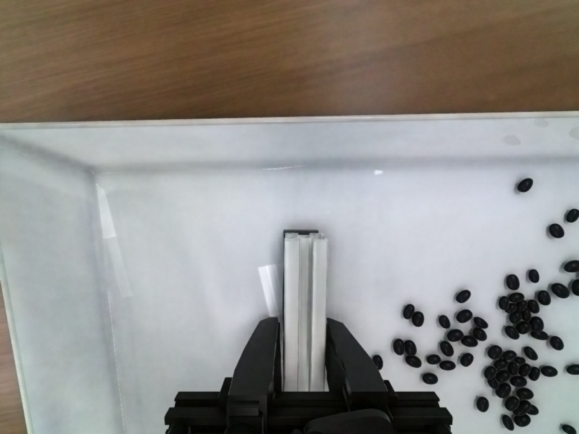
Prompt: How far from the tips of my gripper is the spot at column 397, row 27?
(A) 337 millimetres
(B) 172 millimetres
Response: B

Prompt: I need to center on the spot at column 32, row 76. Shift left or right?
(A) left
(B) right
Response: A

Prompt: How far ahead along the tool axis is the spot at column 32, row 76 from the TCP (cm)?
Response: 1.1 centimetres

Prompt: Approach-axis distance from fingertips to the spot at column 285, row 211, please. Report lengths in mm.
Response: 9 millimetres

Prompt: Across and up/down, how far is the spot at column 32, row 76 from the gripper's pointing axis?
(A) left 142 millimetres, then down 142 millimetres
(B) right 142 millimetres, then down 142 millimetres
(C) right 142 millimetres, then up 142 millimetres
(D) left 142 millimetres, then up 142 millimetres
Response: D

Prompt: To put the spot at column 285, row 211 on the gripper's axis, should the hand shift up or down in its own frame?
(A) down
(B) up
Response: B

